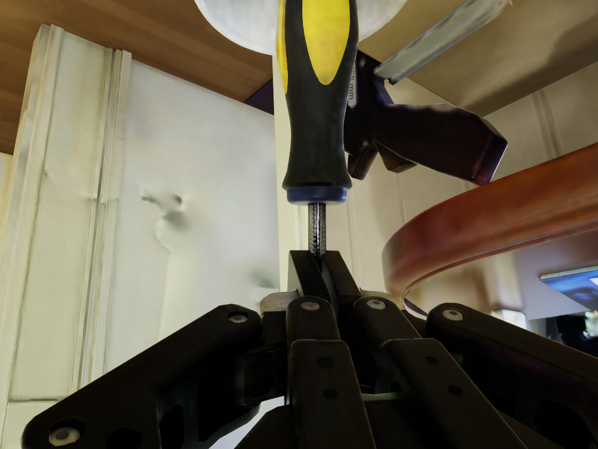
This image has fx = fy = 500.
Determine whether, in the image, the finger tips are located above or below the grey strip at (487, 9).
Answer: The finger tips appear below the grey strip at (487, 9) in the image.
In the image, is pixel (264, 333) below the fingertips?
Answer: Yes.
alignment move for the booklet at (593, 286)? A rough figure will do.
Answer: Shift 23 cm to the right and 9 cm down.
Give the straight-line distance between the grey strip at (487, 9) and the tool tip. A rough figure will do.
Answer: Distance is 25 cm.
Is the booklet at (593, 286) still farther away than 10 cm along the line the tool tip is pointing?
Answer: Yes
